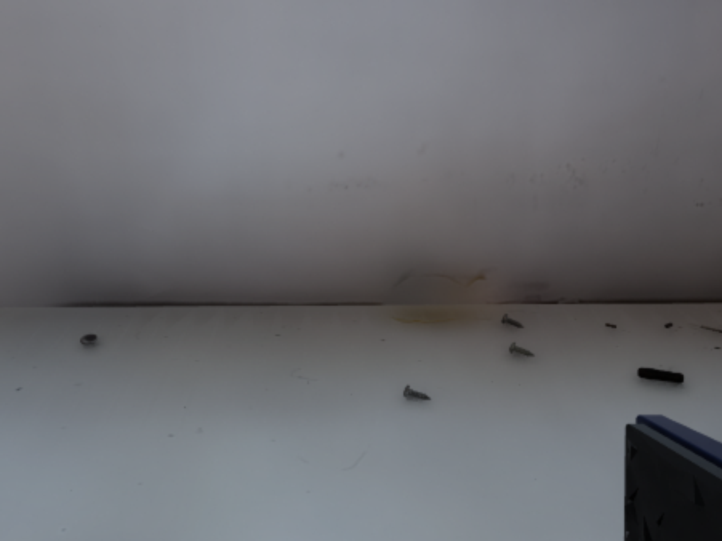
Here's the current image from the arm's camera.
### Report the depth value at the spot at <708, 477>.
Seen from the camera, the spot at <708, 477> lies at a depth of 7.5 cm.

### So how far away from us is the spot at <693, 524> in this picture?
The spot at <693, 524> sits 7.8 cm from the camera.

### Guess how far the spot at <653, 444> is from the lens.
The z-distance from the camera to the spot at <653, 444> is 8.8 cm.

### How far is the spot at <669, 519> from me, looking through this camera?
The depth of the spot at <669, 519> is 8.3 cm.

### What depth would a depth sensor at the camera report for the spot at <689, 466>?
The distance from the camera to the spot at <689, 466> is 7.9 cm.

